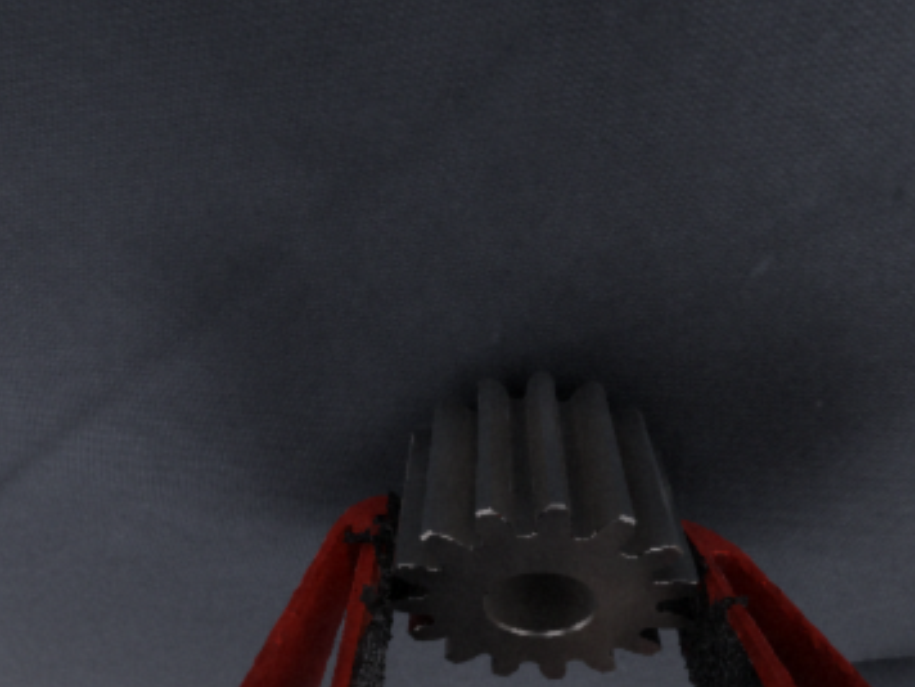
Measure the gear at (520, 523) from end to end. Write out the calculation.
Physical size ≈ 3.8 cm
Endpoints: (399, 517), (683, 532)
Size in the image = √((683 - 399)² + (532 - 517)²) = 284 px
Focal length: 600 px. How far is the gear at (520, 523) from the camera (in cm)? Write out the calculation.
Distance from the camera = focal length · physical size / size in the image = 600 · 3.8 / 284 = 8.0 cm
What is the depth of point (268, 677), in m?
0.064
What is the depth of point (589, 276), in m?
0.084
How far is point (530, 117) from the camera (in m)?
0.072
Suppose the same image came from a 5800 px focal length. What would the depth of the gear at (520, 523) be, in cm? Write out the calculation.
Distance from the camera = focal length · physical size / size in the image = 5800 · 3.8 / 284 = 77.6 cm
